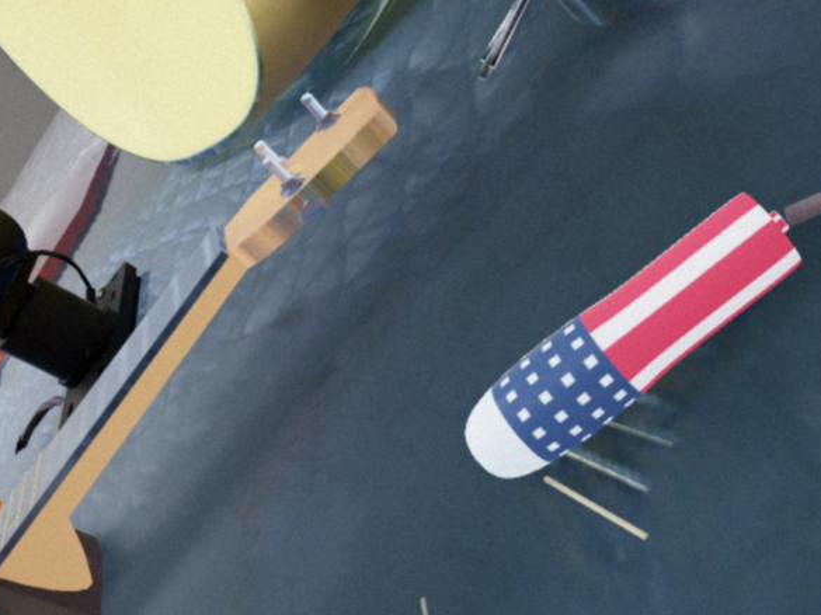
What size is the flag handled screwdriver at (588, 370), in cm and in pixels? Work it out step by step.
True size: about 9.9 cm
Edge pixels: (477, 460), (781, 217)
Size in pixels = sqrt((781 - 477)^2 + (460 - 217)^2) = 389 px
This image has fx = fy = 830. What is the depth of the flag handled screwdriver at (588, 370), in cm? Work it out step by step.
Distance from the camera = focal length * true size / size in pixels = 830 * 9.9 / 389 = 21.1 cm
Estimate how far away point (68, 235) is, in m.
1.040
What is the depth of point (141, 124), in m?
0.718
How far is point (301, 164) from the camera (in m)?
0.377
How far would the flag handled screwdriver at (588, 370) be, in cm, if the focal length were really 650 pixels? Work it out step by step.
Distance from the camera = focal length * true size / size in pixels = 650 * 9.9 / 389 = 16.5 cm
